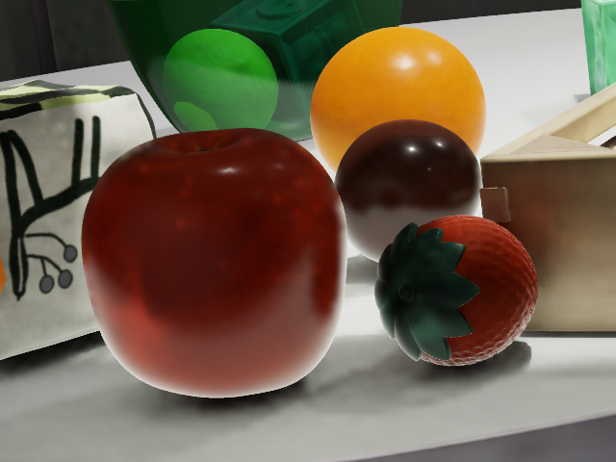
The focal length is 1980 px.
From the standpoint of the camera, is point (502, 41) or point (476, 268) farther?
point (502, 41)

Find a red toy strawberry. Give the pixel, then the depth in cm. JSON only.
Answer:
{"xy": [438, 305], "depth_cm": 54.7}

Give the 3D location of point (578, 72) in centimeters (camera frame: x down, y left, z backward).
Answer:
(-8.9, -15.2, -111.1)

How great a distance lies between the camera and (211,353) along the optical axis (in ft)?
1.77

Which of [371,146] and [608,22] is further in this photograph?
[608,22]

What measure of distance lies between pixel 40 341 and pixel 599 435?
0.653ft

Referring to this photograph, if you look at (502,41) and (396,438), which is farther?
(502,41)

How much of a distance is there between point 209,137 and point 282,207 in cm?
4.4

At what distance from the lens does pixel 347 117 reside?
2.562 ft

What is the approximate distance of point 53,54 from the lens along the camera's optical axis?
154.4cm

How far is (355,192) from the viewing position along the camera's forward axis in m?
0.68

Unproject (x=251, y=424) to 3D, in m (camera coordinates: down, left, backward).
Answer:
(0.053, 0.015, -0.542)

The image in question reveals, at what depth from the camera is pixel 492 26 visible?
4.538 ft

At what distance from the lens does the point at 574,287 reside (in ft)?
1.92

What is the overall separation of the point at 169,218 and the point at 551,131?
146mm

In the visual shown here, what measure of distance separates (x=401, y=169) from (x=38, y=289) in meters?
0.13

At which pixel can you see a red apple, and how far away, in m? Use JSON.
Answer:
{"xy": [184, 243], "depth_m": 0.532}

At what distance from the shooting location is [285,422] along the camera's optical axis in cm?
54.0

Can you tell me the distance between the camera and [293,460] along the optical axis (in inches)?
19.97
